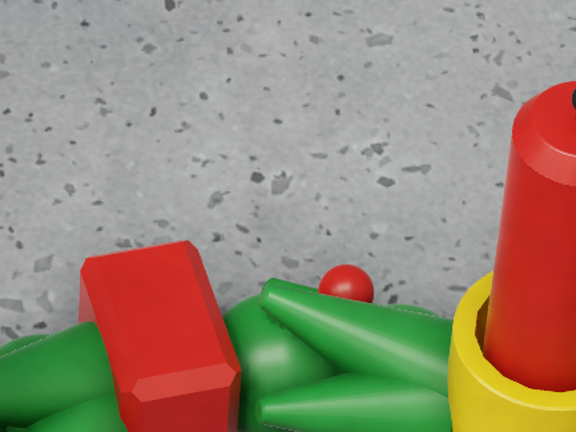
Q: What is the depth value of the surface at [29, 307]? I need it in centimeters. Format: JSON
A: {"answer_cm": 60.2}
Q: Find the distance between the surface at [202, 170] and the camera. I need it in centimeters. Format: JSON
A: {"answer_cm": 61.9}
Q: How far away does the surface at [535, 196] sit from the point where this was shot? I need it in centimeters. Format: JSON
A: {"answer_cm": 53.9}
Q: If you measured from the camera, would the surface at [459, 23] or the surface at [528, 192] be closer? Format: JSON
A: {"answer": "surface at [528, 192]"}
